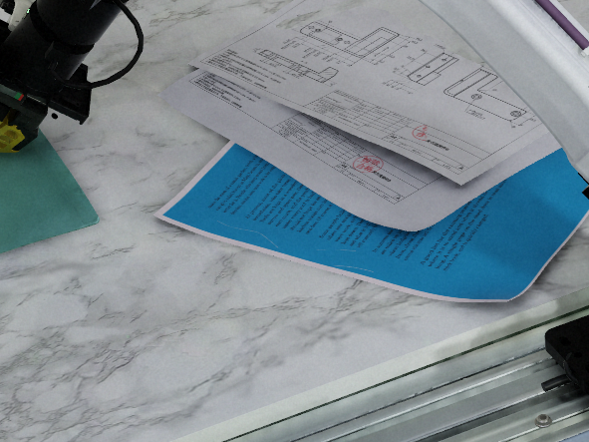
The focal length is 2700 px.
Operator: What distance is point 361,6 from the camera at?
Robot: Approx. 2.26 m.
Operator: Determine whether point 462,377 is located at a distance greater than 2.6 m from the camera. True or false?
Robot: False.
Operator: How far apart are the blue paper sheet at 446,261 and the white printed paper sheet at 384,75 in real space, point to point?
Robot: Approx. 0.26 m.
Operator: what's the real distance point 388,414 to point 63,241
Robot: Approx. 0.33 m.
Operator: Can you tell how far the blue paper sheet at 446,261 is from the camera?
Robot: Approx. 1.96 m.
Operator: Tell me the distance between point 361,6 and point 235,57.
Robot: Approx. 0.13 m.
